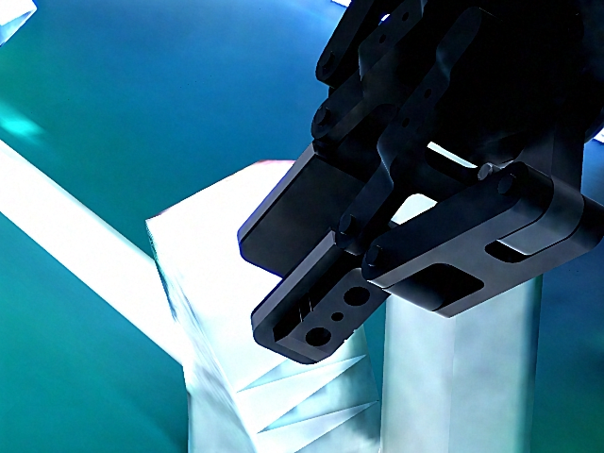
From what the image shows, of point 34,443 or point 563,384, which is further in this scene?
point 563,384

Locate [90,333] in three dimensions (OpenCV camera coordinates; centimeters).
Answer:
(-10.0, 5.1, 103.9)

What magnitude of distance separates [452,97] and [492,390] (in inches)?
12.71

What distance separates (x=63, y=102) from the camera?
4.588 ft

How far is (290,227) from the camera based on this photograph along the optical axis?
58.1 centimetres

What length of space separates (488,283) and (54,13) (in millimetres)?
1105

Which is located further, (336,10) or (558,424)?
(336,10)

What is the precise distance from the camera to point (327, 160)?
0.571 meters

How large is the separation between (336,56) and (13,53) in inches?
36.97

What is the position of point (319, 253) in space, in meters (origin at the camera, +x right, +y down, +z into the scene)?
(0.004, 0.007, 0.546)

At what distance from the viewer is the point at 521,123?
50.1 centimetres

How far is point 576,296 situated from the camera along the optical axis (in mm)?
1128

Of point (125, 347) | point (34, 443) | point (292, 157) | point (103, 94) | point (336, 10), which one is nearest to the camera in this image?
point (34, 443)

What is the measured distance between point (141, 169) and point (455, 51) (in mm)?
785

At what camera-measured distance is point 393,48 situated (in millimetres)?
545

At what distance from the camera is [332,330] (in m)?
0.552

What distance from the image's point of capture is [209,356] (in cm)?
87.7

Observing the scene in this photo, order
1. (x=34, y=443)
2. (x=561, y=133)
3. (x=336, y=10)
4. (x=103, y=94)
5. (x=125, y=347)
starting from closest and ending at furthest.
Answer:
(x=561, y=133)
(x=34, y=443)
(x=125, y=347)
(x=103, y=94)
(x=336, y=10)

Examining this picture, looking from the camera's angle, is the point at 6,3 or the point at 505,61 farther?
the point at 6,3

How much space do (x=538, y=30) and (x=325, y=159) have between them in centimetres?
8.6

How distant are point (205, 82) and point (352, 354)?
59.0 cm

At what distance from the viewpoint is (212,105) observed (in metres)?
1.399

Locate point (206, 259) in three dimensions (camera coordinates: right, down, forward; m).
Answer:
(-0.039, 0.013, 0.892)
